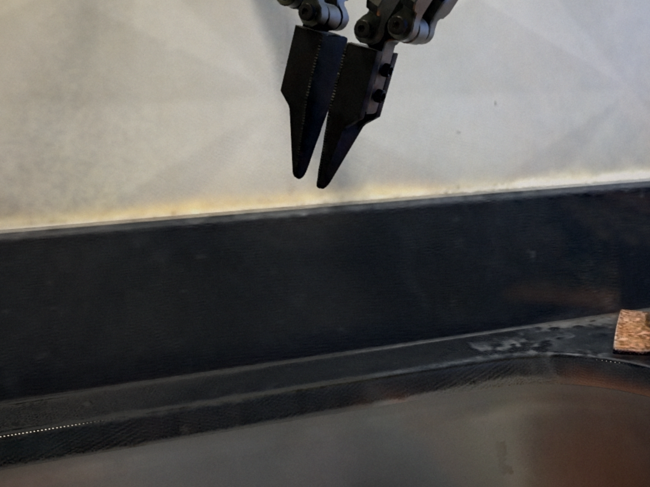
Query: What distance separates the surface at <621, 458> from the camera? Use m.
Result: roughly 0.428 m
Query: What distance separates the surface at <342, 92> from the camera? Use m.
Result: roughly 0.238 m
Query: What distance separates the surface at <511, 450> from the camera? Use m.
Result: roughly 0.449 m
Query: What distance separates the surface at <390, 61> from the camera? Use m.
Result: roughly 0.242 m
